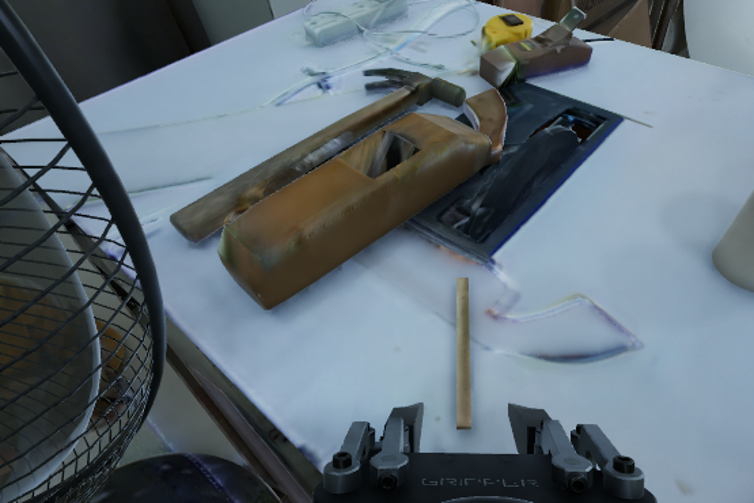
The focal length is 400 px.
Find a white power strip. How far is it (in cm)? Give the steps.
Location: (382, 12)
Opposite edges: (308, 35), (407, 0)
Span in pixels = sqrt((407 - 308)**2 + (35 - 0)**2) = 105 px
True span ~ 15.1 cm
Depth = focal length * true span / span in pixels = 400 * 15.1 / 105 = 57.5 cm
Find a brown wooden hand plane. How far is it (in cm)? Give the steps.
Location: (356, 215)
Opposite edges: (343, 152), (394, 228)
Span in pixels = sqrt((394 - 343)**2 + (228 - 152)**2) = 92 px
True span ~ 6.9 cm
Depth = focal length * true span / span in pixels = 400 * 6.9 / 92 = 30.0 cm
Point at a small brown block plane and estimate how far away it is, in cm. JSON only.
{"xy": [537, 64], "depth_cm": 45.5}
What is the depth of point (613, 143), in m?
0.40
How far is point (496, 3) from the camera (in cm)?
99.5
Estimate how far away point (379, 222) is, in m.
0.31
